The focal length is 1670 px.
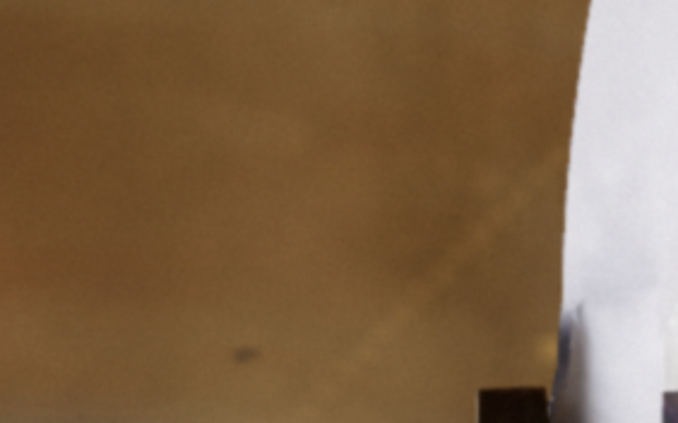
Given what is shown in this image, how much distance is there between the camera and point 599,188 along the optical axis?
139mm

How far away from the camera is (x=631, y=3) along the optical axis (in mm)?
124

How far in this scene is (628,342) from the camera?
0.485 feet

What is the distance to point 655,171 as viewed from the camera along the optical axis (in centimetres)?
14.2

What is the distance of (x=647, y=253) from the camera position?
14.7 cm

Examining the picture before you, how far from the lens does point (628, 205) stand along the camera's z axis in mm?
143

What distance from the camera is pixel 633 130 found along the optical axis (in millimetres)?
137
